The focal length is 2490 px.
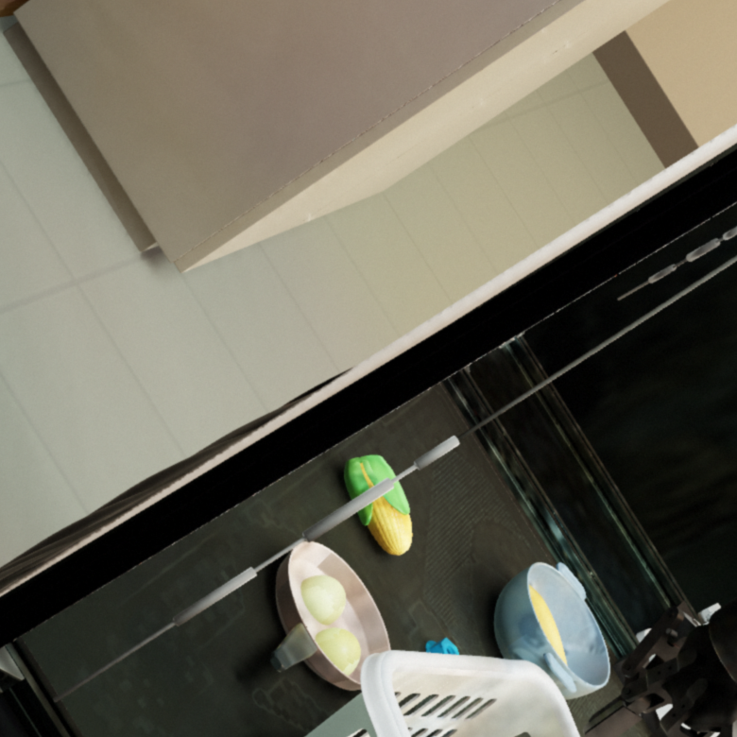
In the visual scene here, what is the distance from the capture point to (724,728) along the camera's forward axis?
1650mm

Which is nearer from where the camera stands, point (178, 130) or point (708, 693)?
point (708, 693)

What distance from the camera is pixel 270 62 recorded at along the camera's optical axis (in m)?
3.486

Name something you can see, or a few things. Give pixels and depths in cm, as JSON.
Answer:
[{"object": "white basket", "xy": [495, 724], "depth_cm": 180.8}]

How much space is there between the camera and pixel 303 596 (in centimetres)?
180.7

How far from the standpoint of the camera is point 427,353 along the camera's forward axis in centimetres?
114.6

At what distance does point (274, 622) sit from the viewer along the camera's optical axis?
176.1 cm

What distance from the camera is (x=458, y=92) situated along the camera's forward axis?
3.493m

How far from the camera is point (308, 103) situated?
11.415ft

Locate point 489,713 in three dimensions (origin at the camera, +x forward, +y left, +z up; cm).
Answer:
(180.3, -8.8, -25.0)

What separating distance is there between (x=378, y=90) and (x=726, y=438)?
119.4 cm

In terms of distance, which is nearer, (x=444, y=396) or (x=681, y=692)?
(x=681, y=692)

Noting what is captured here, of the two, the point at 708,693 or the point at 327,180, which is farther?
the point at 327,180

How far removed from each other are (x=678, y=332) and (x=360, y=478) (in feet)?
1.739

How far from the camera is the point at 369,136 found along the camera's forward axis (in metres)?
3.462

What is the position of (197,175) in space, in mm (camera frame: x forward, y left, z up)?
(3557, 244, 276)

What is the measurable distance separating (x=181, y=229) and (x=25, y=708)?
216.4 cm

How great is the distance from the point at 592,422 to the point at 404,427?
0.372 metres
